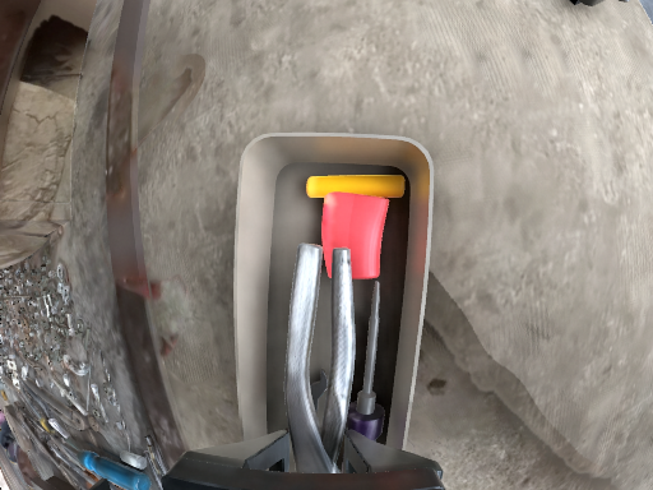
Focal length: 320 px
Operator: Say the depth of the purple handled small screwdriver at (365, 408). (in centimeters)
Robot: 14.1
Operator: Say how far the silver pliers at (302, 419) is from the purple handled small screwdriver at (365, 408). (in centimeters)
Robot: 3.4
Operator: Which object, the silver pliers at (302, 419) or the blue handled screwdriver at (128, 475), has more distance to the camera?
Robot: blue handled screwdriver
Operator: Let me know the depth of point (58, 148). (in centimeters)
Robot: 21.9
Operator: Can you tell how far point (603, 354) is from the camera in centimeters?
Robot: 12.3
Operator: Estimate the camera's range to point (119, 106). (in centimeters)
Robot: 20.8
